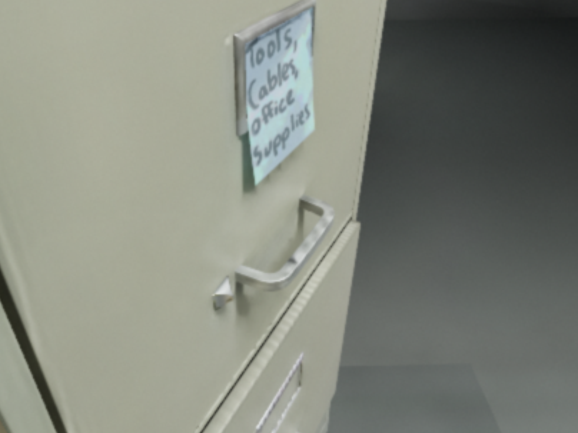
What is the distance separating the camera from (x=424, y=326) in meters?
2.12

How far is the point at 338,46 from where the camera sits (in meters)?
0.34

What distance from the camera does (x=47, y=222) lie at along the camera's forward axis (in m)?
0.15

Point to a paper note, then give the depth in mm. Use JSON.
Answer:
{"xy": [282, 106], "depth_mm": 275}

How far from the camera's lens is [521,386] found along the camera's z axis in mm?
1918

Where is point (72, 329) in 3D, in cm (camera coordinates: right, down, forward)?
(-8.1, 4.2, 18.1)

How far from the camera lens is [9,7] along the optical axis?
11.9cm

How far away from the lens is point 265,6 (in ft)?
0.76

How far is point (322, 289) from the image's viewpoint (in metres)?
0.46

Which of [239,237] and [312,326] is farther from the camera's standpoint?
[312,326]

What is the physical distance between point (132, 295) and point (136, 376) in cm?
4.9

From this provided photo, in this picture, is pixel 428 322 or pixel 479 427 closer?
pixel 479 427

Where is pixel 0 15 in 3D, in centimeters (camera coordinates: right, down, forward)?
(-7.4, -5.2, 11.7)

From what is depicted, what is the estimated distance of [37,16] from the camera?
0.416ft

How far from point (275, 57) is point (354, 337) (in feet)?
6.24

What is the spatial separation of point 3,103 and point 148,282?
0.11 meters

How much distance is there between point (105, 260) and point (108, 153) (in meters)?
0.04
